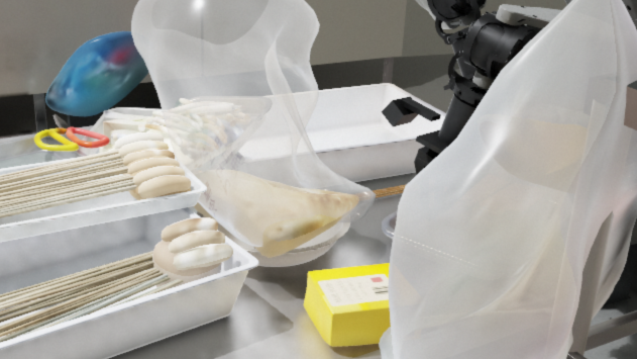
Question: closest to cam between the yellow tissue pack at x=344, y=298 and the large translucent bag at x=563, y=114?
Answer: large translucent bag

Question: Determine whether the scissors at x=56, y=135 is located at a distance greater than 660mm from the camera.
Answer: yes

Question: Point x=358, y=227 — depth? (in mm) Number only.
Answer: 1128

